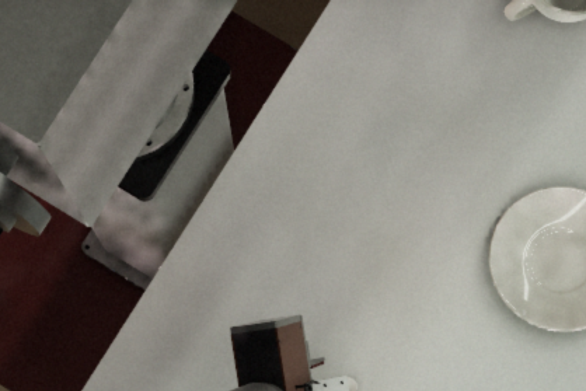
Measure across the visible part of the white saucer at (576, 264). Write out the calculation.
Real size ≈ 15.0 cm
Edges: (562, 186), (562, 332)
Size in the image = 332 − 186 = 146 px
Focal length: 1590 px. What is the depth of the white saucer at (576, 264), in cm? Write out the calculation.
Depth = focal length × real size / size in the image = 1590 × 15.0 / 146 = 163.4 cm
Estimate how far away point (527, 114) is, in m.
1.65
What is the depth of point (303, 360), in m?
1.46
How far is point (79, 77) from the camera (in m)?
1.03
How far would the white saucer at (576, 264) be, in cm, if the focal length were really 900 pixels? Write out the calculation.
Depth = focal length × real size / size in the image = 900 × 15.0 / 146 = 92.5 cm
